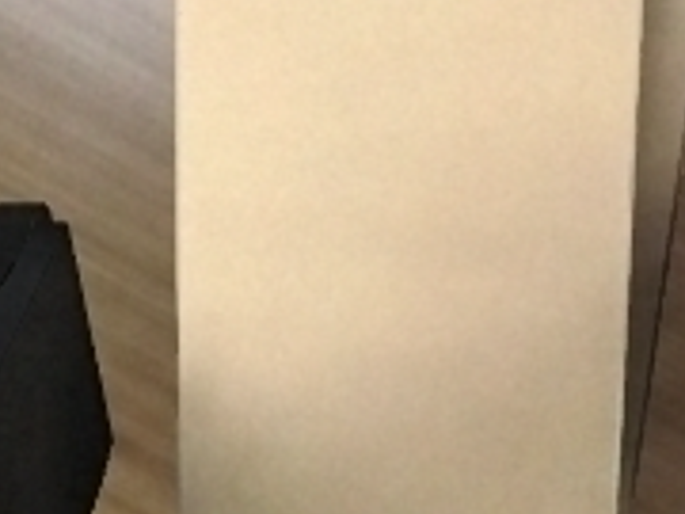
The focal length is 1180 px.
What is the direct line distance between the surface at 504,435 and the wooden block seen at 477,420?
0.2 centimeters

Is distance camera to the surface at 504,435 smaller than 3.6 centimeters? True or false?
False

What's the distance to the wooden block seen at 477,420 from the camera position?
7.9 centimeters

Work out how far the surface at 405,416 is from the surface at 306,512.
0.9 centimeters

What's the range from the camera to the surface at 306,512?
8.2 centimeters

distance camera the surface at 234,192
7.7 centimeters

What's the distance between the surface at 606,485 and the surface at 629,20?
3.1 centimeters

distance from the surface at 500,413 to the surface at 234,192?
2.3 centimeters

